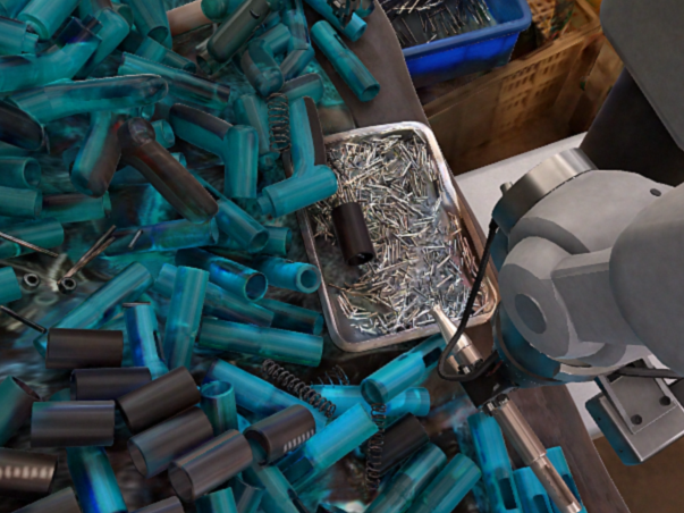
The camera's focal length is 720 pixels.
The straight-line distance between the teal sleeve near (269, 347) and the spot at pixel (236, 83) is 14.0 inches.
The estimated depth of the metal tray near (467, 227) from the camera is 30.6 inches.
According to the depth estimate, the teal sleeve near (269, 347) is 26.9 inches from the camera.
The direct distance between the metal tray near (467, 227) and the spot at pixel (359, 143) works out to 6.3 inches.
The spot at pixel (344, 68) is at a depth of 34.1 inches.
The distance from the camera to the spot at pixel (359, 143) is 32.5 inches.
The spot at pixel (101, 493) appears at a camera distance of 21.3 inches.
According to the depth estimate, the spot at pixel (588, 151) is 31.5 inches from the camera.
